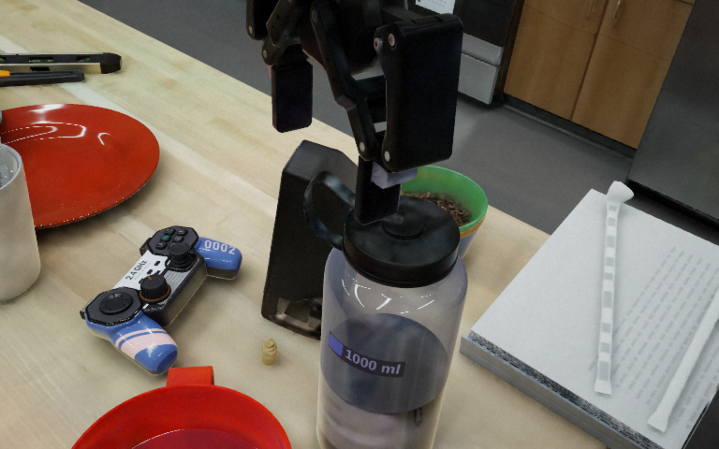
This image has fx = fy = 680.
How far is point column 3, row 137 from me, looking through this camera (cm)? 81.0
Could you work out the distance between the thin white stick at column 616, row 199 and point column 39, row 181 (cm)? 60.7
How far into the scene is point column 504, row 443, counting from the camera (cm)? 53.0
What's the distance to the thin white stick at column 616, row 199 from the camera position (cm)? 65.1
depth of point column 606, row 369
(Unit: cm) 53.6
